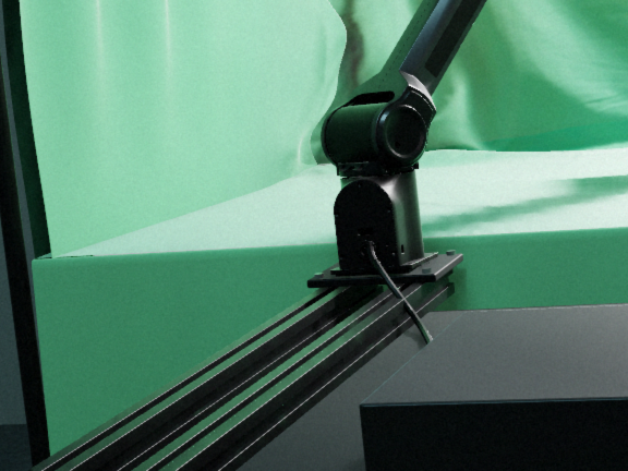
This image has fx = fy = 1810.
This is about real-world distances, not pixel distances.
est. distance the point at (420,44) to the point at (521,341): 0.64 m.
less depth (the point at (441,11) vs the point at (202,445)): The point at (202,445).
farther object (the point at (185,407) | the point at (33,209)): The point at (33,209).
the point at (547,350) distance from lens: 1.10 m.
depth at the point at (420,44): 1.72 m.
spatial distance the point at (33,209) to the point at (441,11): 0.50 m.
